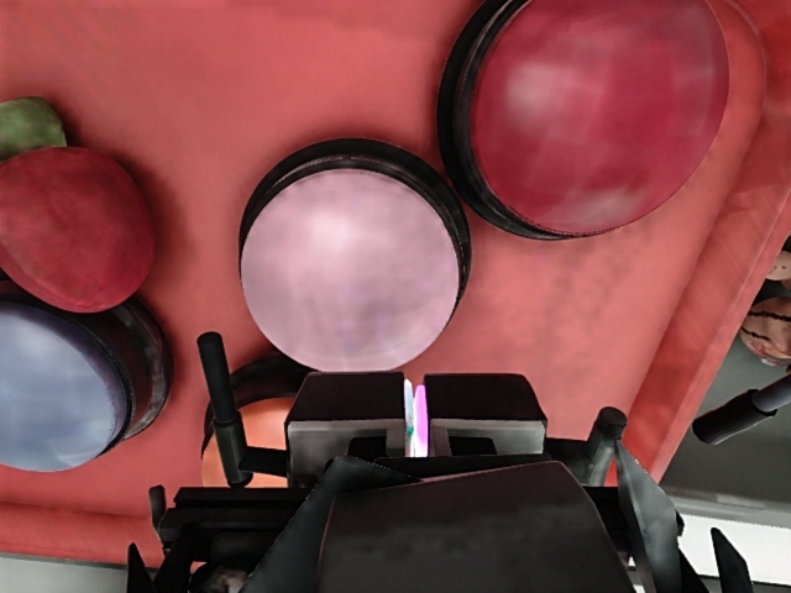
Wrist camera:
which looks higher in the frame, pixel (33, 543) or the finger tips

the finger tips

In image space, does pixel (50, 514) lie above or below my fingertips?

below

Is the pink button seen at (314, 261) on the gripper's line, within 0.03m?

no

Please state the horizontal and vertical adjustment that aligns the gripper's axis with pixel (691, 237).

right: 0.113m / up: 0.031m

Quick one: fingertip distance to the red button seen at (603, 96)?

0.097m

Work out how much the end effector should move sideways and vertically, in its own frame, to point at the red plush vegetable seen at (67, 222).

left: 0.101m / up: 0.047m

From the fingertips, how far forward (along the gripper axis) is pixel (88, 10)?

0.059m

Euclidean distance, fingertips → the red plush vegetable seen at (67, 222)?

0.113m

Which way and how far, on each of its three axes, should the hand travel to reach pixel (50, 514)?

left: 0.184m / down: 0.115m / forward: 0.057m

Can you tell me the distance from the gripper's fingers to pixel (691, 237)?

0.131m

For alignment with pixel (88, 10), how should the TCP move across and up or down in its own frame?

left: 0.106m / up: 0.108m

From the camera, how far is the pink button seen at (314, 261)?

0.136m

